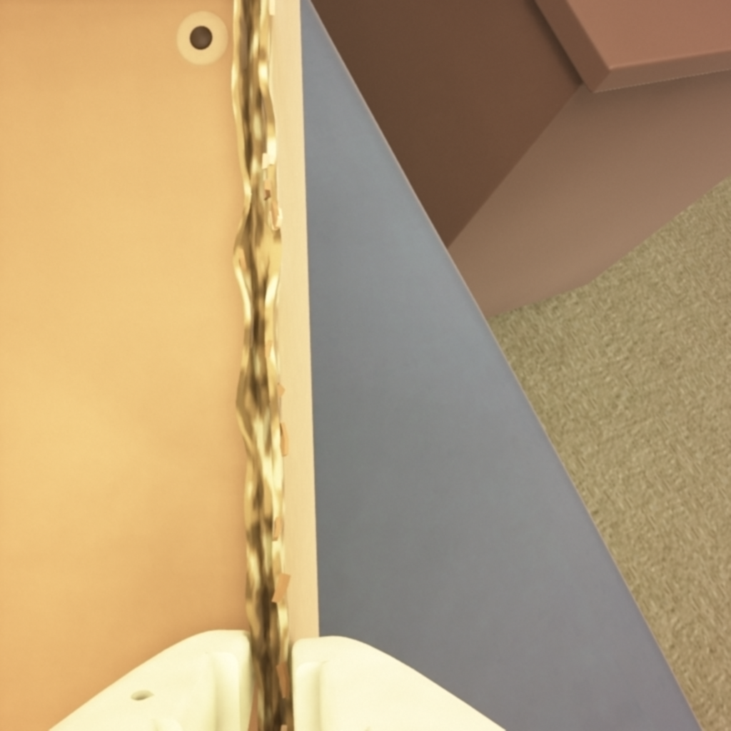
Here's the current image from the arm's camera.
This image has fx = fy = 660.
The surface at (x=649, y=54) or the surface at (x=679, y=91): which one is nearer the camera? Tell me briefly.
That's the surface at (x=649, y=54).

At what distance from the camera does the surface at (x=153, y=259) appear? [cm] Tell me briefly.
9.1 cm.

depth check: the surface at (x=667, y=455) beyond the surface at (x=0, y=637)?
yes

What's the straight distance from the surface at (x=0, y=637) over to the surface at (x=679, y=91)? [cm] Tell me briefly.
Roughly 65.4 cm in a straight line.

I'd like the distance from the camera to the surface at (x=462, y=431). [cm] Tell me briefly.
Estimated at 25.8 cm.

